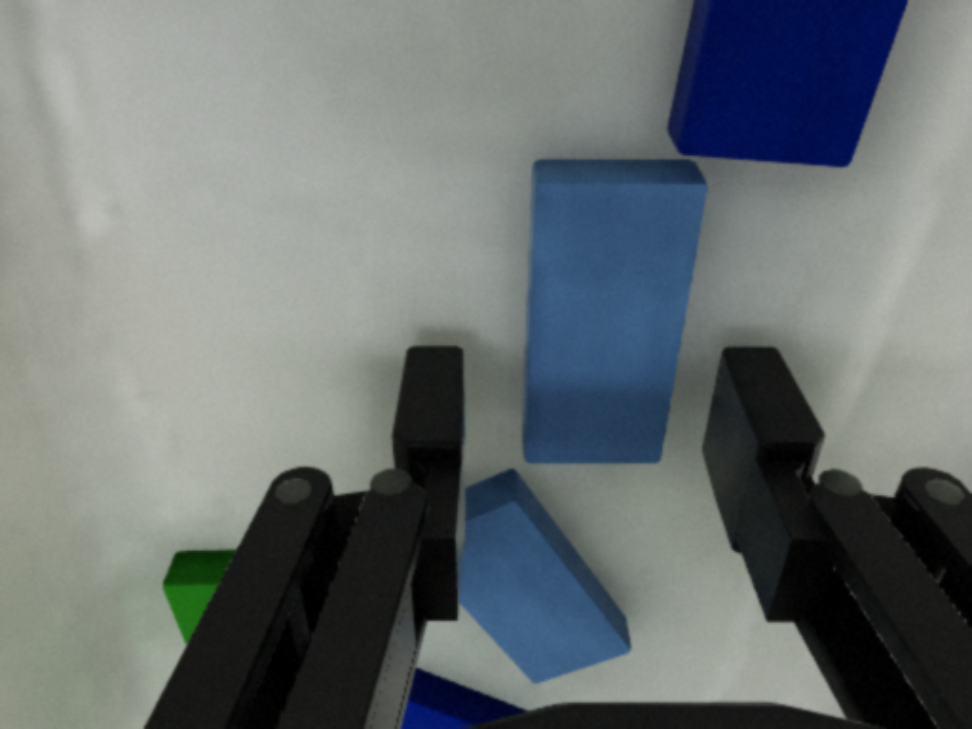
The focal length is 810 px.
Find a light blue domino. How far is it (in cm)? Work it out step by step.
Position in the image: (631, 255)
Endpoints: (525, 308), (685, 314)
Apparent size = √((685 - 525)² + (314 - 308)²) = 160 px
True size ≈ 2.0 cm
Distance from the camera = focal length · true size / apparent size = 810 · 2.0 / 160 = 10.1 cm
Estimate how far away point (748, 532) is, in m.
0.094
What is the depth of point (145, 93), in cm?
9.3
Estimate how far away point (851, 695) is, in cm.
8.0
